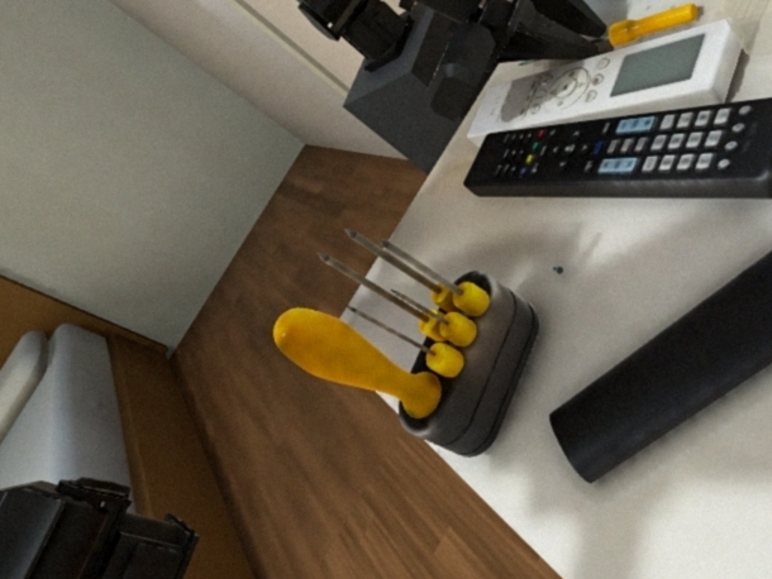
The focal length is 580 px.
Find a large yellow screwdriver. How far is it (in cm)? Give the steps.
Pixel: (370, 365)
Edges: (346, 384), (368, 340)
Apparent size = √((368 - 346)² + (384 - 340)²) = 49 px
Physical size ≈ 2.4 cm
Depth = focal length × physical size / apparent size = 580 × 2.4 / 49 = 28.4 cm
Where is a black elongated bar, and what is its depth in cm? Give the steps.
Pixel: (663, 371)
Edges: (691, 308), (741, 384)
Apparent size = √((741 - 691)² + (384 - 308)²) = 91 px
Physical size ≈ 3.8 cm
Depth = focal length × physical size / apparent size = 580 × 3.8 / 91 = 24.2 cm
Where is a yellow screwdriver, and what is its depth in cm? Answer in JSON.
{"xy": [632, 27], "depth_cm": 39.3}
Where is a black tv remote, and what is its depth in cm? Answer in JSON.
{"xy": [677, 162], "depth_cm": 30.2}
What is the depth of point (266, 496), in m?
1.768
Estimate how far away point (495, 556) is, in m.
1.101
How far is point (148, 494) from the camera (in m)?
1.662
